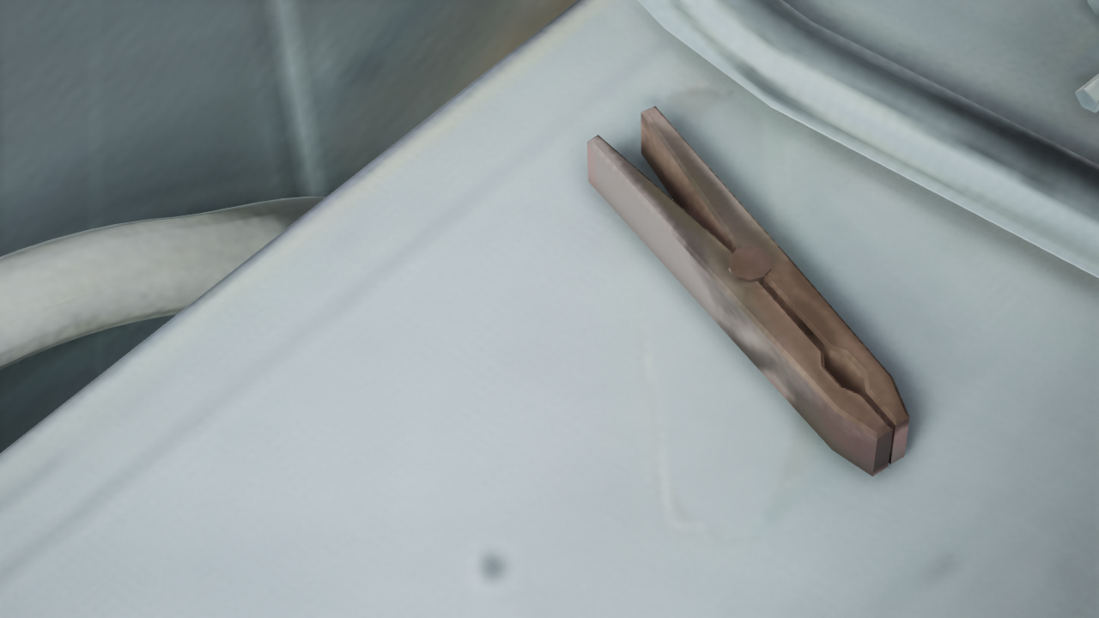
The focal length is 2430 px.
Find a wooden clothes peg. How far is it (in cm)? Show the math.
Position in the image: (763, 278)
Edge pixels: (717, 323), (790, 259)
Span in the image = √((790 − 717)² + (323 − 259)²) = 97 px
Physical span ≈ 1.4 cm
Depth = focal length × physical span / span in the image = 2430 × 1.4 / 97 = 35.1 cm
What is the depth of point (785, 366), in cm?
32.0
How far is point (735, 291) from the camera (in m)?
0.325
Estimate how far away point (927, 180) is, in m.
0.336
